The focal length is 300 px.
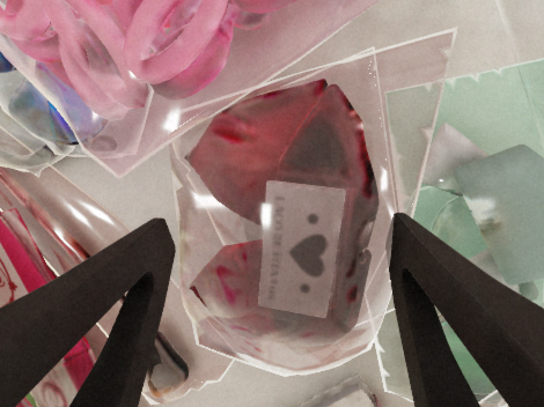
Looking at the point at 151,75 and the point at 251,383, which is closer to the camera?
the point at 151,75

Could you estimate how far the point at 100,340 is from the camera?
0.16m

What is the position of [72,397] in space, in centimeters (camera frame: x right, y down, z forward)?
(-9.1, 9.0, 15.4)

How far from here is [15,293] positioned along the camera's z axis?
0.469ft

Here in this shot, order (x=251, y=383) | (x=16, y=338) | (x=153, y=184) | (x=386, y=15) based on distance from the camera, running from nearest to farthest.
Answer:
(x=16, y=338), (x=386, y=15), (x=153, y=184), (x=251, y=383)

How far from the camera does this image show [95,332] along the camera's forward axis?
6.29 inches

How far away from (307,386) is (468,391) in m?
0.11

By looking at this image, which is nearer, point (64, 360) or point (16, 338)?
point (16, 338)

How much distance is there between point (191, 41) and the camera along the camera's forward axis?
72 mm

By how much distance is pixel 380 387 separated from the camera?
0.15 metres

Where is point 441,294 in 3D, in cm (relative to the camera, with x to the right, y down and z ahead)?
(3.3, 1.7, 5.5)

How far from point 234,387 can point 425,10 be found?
195 millimetres

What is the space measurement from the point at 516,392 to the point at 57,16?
117 mm

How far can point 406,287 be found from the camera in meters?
0.07

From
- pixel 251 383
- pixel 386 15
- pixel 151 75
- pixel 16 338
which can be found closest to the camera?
pixel 16 338

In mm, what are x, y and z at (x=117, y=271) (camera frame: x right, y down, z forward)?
(-32, 14, 69)

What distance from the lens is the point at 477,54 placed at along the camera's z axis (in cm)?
11.5

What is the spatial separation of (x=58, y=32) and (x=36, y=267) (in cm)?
10.0

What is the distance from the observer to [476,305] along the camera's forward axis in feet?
0.15

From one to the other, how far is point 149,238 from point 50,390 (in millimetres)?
128

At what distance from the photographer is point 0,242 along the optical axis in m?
0.14

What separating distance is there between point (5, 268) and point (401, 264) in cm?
15.8

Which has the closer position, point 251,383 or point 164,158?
point 164,158
